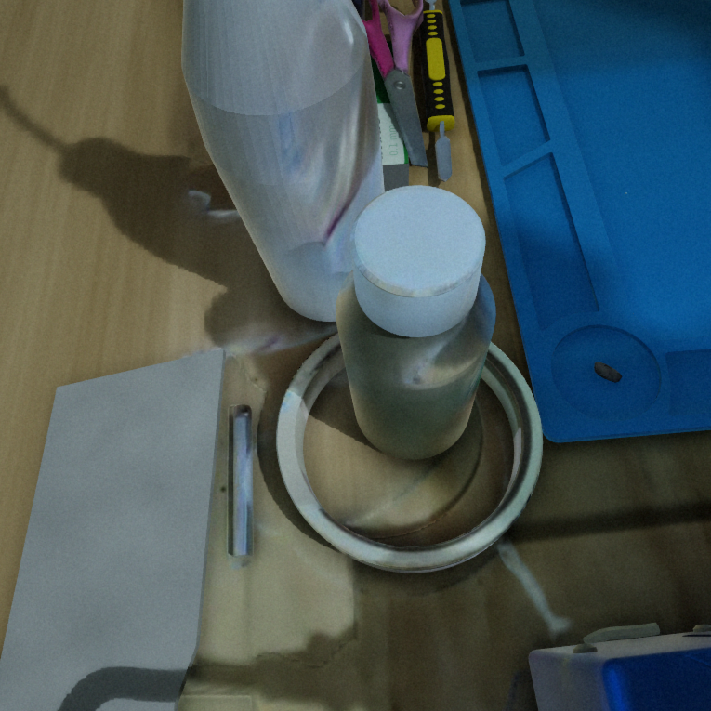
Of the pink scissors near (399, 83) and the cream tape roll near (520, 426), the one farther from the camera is the pink scissors.
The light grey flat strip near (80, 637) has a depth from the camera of 22 cm.
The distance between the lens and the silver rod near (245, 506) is 23 cm.
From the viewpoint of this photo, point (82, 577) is 23 cm away.
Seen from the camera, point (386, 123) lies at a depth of 32 cm.
